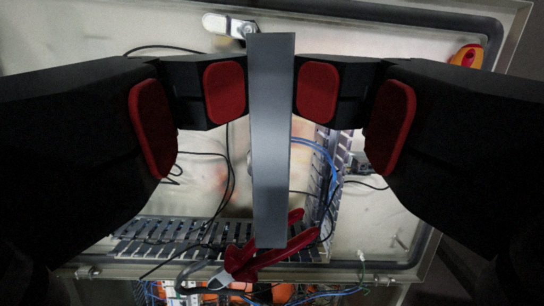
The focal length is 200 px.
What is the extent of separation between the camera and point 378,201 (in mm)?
295

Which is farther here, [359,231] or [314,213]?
[359,231]

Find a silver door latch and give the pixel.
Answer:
[234, 28]

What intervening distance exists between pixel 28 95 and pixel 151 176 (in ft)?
0.119

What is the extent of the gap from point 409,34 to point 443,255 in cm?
138.3

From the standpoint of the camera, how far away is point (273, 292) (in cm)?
58.2

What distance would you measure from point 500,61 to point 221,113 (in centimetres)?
33.1

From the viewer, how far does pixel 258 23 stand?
0.218 meters

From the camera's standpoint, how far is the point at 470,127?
50mm

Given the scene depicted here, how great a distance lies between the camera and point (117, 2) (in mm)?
207

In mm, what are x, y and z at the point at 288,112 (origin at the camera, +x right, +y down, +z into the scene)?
(11, -29, 144)

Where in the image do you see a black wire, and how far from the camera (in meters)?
[154, 46], 0.216 meters

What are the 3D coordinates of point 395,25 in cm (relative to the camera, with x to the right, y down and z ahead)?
(13.3, -13.7, 21.9)

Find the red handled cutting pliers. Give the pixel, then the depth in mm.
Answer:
[235, 257], 234 mm

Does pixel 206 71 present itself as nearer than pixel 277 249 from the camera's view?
Yes

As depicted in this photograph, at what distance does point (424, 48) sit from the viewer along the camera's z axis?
0.233 meters

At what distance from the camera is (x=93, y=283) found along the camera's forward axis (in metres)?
0.401

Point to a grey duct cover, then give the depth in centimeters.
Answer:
[279, 70], 13.4 centimeters

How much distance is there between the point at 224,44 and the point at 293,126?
12.1 centimetres

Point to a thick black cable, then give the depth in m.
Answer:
[182,289], 0.314 m

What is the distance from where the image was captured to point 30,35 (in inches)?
8.36

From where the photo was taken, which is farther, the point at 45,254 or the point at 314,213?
the point at 314,213
